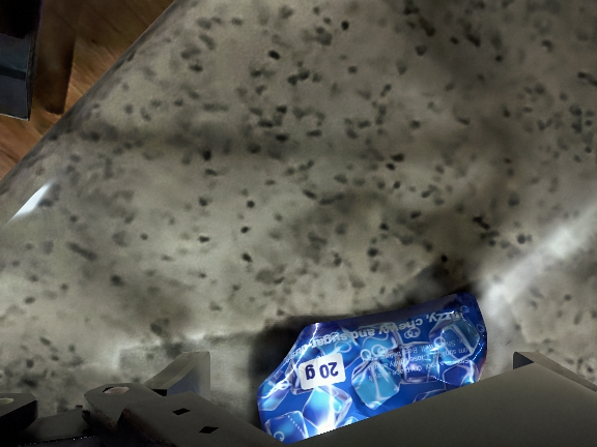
From where the camera is, is the point at (96, 156) the more distant one compared to the point at (88, 33)? Answer: No
Roughly how far is the point at (231, 396) from the point at (187, 179) in the actual scene, in mm? Answer: 72 mm
Estimate, in the real 3D scene, the distance from the point at (530, 258) to the point at (5, 360). Measure in mm. Answer: 167 mm
Say the depth of the point at (530, 258). Measure in mm. Answer: 148 mm
How far away from the viewer does the point at (231, 396) sit, in mm? Answer: 158 mm
